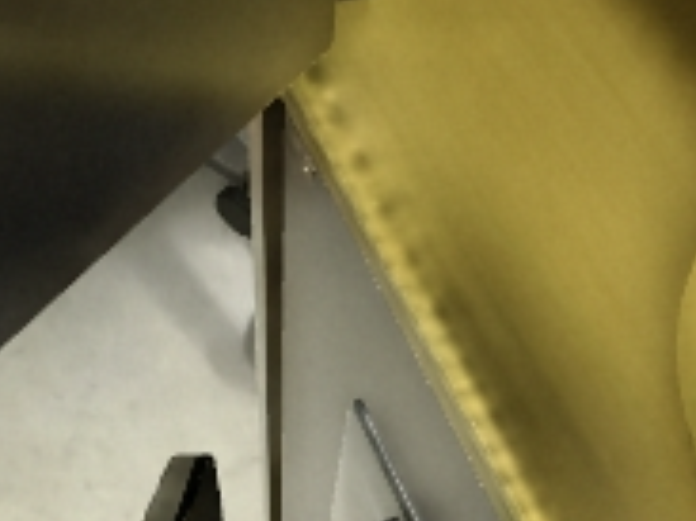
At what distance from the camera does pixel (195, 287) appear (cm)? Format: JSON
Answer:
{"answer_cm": 107.0}
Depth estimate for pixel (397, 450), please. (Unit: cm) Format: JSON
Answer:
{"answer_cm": 27.5}
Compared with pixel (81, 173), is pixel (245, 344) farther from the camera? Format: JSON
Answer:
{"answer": true}
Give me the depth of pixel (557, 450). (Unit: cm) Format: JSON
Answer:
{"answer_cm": 19.1}
